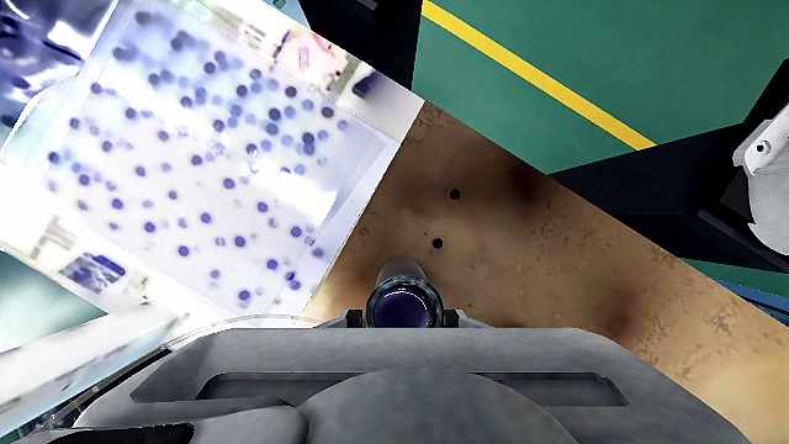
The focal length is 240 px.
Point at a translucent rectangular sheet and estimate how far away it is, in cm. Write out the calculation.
Location: (247, 138)
Endpoints: (91, 92), (320, 227)
Span in the image = √((320 − 91)² + (227 − 92)²) = 266 px
Real span ≈ 31.3 cm
Distance from the camera = focal length × real span ÷ span in the image = 240 × 31.3 ÷ 266 = 28.2 cm
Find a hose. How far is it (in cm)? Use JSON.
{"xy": [84, 397], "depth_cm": 13.9}
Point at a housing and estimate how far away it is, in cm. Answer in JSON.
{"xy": [398, 269], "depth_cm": 23.7}
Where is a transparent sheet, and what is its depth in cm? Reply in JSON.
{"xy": [296, 304], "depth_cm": 29.4}
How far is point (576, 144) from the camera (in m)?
1.054
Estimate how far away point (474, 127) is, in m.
1.052
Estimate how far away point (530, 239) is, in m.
0.293
